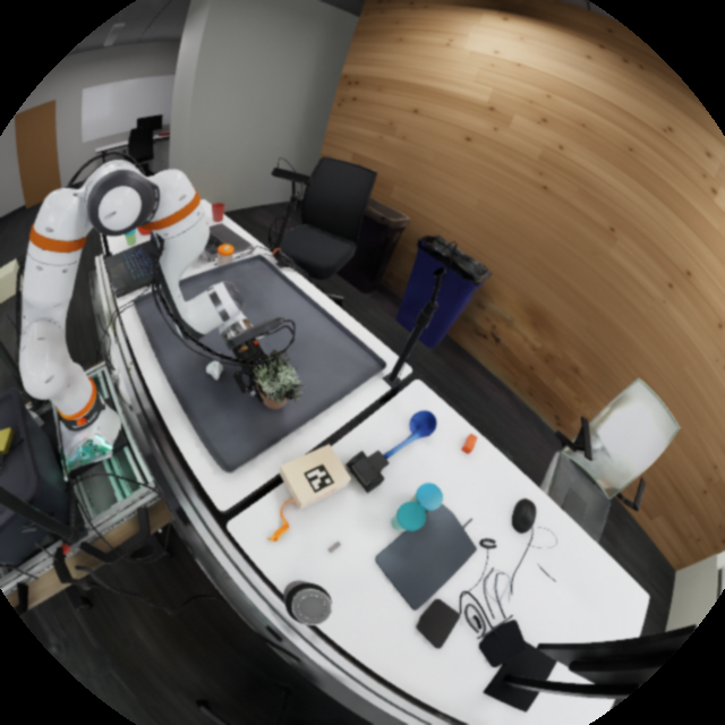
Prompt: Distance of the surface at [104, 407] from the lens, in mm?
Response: 530 mm

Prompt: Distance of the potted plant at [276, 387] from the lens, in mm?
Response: 700 mm

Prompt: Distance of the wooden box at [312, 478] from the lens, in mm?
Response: 633 mm

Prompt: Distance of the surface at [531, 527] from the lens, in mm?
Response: 695 mm

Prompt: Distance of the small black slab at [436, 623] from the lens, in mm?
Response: 485 mm

